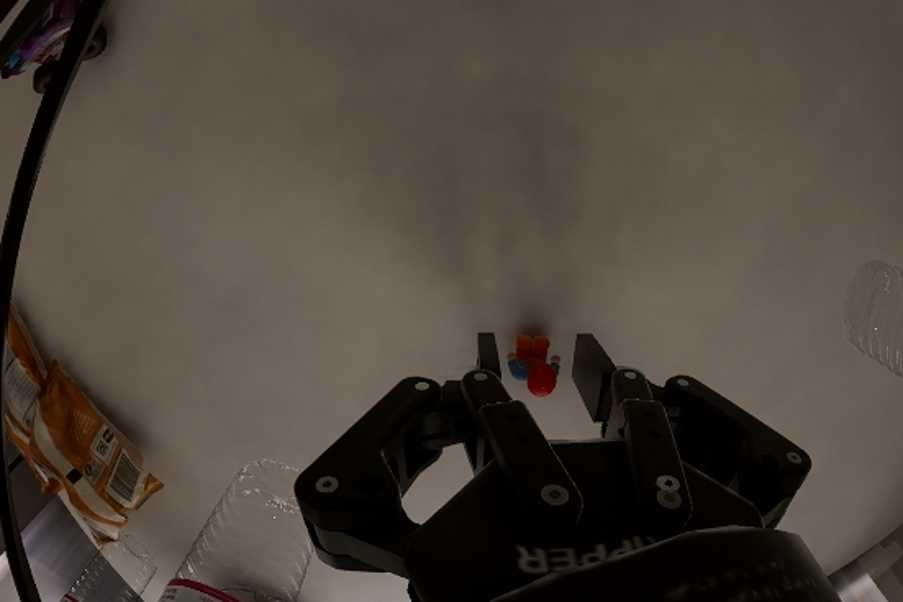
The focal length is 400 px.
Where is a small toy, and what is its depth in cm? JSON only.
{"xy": [538, 379], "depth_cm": 15.4}
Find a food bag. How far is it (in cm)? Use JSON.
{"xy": [92, 451], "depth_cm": 19.3}
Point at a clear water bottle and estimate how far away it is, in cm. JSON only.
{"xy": [897, 333], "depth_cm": 11.8}
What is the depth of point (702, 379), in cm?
19.0
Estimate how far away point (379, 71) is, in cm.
14.3
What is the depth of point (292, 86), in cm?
14.5
